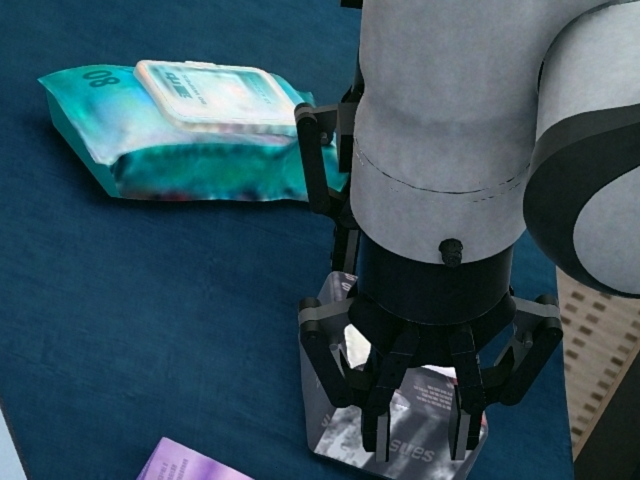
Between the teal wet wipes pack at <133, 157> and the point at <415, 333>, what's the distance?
0.30 meters

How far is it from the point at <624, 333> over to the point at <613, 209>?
1.43 meters

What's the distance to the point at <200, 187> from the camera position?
1.65 meters

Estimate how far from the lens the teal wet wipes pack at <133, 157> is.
1.61 meters

